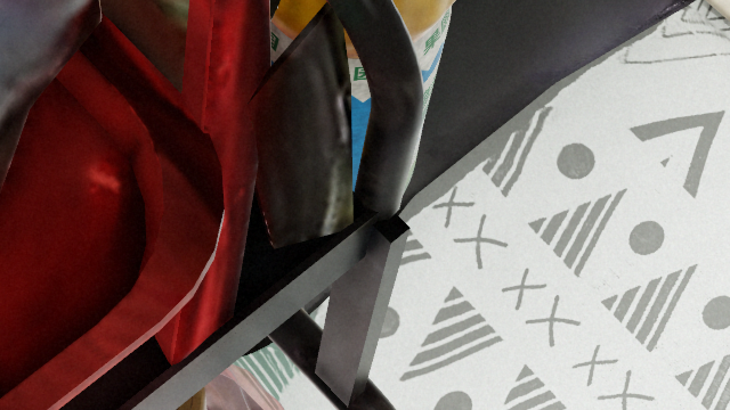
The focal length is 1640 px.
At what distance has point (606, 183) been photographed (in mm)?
717

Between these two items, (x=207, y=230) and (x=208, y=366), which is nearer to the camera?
(x=207, y=230)

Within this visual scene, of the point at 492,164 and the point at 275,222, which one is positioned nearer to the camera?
the point at 275,222

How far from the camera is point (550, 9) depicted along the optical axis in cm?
76.0

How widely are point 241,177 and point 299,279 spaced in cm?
3.6

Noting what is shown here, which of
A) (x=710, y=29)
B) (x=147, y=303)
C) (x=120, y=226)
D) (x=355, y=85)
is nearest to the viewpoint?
(x=147, y=303)

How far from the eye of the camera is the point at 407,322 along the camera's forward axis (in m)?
0.68

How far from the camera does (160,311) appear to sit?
0.30m

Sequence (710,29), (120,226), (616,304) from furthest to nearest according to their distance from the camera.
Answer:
(710,29)
(616,304)
(120,226)

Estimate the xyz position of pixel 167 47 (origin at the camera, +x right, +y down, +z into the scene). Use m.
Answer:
(-0.043, -0.034, 0.356)

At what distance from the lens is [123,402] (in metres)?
0.34

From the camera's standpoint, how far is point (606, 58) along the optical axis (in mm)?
746

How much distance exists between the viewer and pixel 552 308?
0.69 metres

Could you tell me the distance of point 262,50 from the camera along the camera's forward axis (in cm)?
31.9

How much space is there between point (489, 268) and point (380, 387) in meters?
0.07

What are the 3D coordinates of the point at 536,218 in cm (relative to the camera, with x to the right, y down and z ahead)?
(7.4, 0.6, 70.8)

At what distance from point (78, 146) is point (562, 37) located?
455mm

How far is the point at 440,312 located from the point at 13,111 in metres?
0.40

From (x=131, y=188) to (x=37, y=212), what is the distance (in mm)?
19

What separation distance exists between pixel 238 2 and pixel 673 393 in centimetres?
41.6

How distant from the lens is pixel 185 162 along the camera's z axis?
315 millimetres

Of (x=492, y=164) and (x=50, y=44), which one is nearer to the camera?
(x=50, y=44)

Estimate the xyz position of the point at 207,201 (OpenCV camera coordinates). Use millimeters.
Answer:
(-30, -1, 311)
